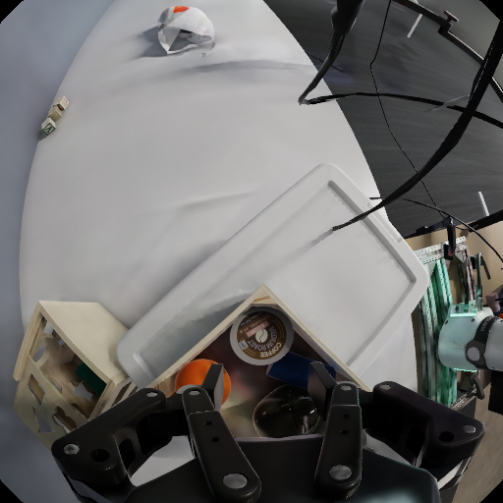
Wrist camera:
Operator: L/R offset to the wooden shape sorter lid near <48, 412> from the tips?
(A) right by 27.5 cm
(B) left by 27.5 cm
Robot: B
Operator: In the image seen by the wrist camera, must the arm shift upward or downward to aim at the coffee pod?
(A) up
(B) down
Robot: A
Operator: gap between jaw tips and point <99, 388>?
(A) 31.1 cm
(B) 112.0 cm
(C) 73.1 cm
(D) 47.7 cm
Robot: A
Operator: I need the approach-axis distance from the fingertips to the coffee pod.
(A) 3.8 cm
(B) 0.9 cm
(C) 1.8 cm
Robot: A
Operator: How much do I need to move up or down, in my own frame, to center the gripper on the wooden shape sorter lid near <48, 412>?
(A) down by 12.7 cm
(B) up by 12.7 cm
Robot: A
